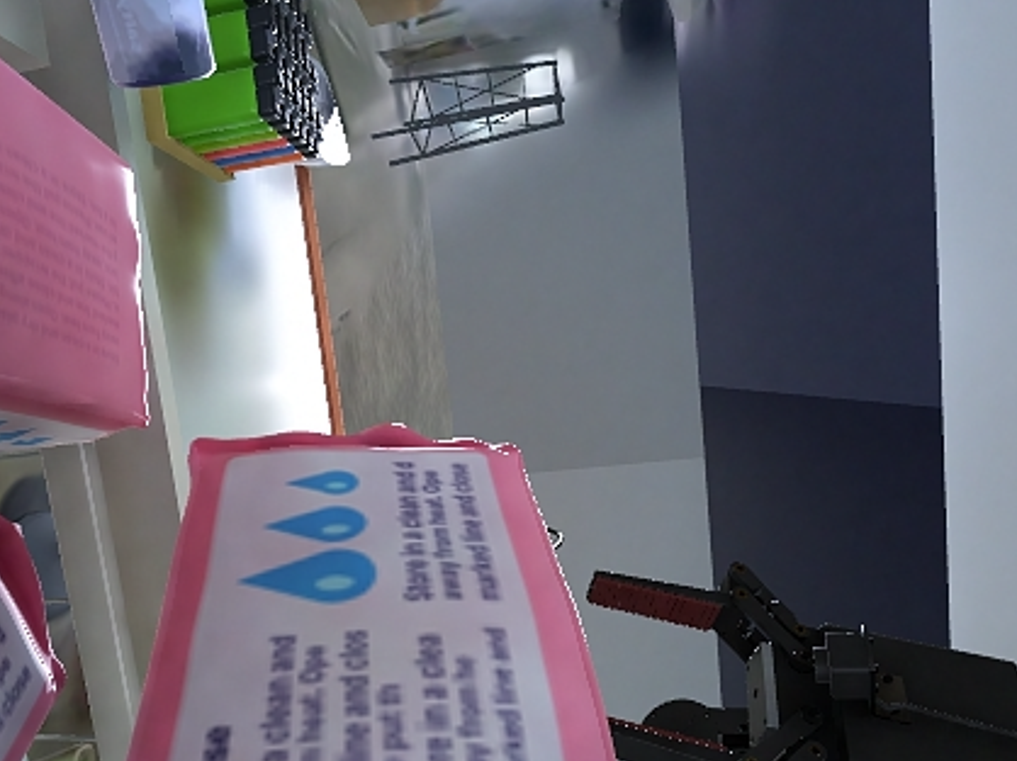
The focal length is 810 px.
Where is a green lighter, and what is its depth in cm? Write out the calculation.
Position in the image: (229, 100)
Endpoints: (165, 111), (281, 89)
Span in pixels = √((281 − 165)² + (111 − 89)²) = 118 px
Physical span ≈ 5.2 cm
Distance from the camera = focal length × physical span ÷ span in pixels = 810 × 5.2 ÷ 118 = 35.7 cm
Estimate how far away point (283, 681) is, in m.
0.130
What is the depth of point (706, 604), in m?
0.453
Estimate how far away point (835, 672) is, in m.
0.382
